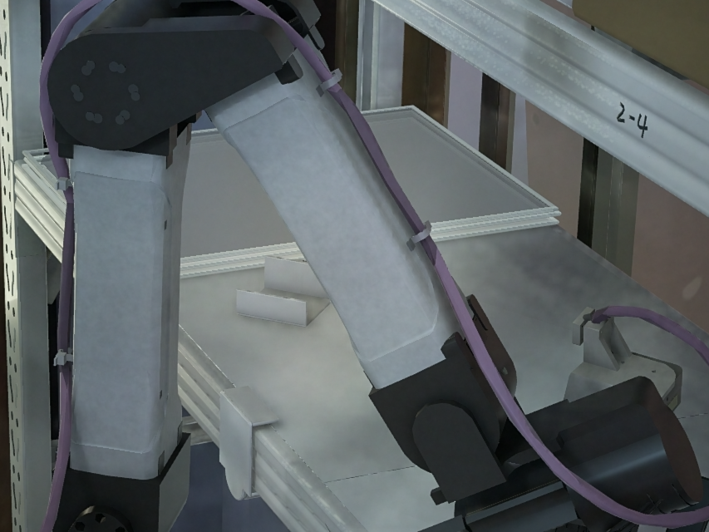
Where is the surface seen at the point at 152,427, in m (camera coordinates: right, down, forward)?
(-0.111, 0.089, 1.318)

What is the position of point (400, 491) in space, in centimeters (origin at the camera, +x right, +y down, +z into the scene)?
(3.2, 15.6, 165.1)

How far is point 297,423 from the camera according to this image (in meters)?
1.744

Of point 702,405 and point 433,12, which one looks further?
point 702,405

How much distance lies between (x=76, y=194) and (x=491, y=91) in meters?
1.329

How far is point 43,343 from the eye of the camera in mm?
2325

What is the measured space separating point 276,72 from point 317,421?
1.886ft

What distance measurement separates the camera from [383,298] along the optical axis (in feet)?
4.120

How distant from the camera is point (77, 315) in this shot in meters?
1.304

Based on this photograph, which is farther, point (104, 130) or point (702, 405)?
point (702, 405)

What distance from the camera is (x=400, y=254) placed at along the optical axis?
125.0 cm

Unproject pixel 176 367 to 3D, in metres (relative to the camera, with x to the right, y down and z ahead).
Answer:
(-0.099, 0.057, 1.338)

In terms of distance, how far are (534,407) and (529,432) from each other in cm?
54.0

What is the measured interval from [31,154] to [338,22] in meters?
0.718

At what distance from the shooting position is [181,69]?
1.211 meters

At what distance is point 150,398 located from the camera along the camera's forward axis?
131.3cm

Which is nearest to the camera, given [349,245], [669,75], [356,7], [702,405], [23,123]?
[669,75]

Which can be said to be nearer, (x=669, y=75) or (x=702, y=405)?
(x=669, y=75)

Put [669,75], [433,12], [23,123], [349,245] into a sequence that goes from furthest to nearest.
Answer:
[23,123], [433,12], [349,245], [669,75]

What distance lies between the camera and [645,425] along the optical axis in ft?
4.144

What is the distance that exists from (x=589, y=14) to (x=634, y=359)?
266 millimetres

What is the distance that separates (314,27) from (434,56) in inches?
64.08

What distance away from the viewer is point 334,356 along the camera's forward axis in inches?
73.01
